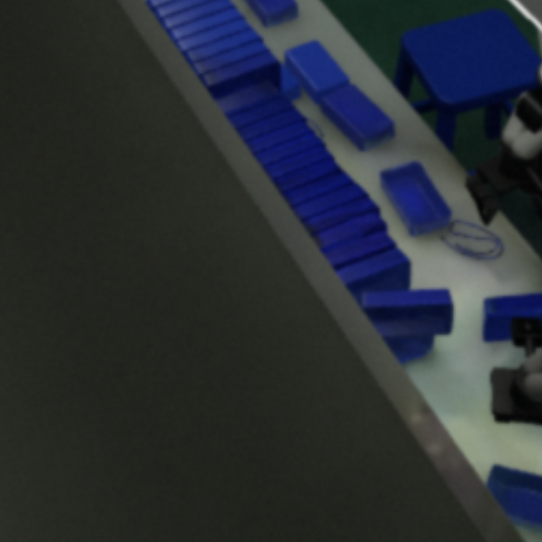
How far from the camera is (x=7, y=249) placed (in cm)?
185.5

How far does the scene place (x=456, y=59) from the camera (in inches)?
123.23

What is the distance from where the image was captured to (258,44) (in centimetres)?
237.2

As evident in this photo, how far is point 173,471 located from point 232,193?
0.445 metres

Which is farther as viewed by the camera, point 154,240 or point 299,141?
point 299,141

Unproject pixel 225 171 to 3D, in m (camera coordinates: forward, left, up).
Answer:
(1.931, 0.063, 0.139)

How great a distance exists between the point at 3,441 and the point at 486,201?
0.822m

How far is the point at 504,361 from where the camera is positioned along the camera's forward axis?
220.5 centimetres

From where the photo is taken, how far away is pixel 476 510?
5.161 feet

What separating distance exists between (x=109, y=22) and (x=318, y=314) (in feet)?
2.207

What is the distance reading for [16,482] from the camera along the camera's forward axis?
1.621 m

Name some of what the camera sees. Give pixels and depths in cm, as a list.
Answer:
- blue case (316,80): 259.5 cm

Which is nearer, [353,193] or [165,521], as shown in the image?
[165,521]

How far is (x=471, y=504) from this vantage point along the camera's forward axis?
5.179ft

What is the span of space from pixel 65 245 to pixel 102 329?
15.7 cm

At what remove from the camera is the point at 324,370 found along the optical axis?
1.706 metres

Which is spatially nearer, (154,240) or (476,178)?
(154,240)

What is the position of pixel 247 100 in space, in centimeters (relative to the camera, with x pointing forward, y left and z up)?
(238.6, 4.1, 29.6)
